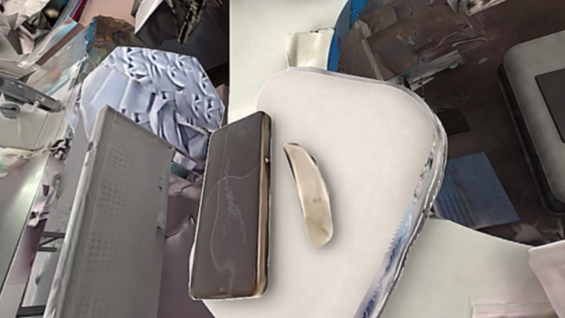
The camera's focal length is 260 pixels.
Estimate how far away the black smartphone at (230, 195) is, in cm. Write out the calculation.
Real size ≈ 16.2 cm
Endpoints: (227, 300), (233, 121)
Apparent size = √((233 − 227)² + (300 − 121)²) = 179 px
Distance = focal length × real size / apparent size = 260 × 16.2 / 179 = 23.5 cm
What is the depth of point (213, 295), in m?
0.204
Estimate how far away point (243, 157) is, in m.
0.247
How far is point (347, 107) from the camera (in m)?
0.225
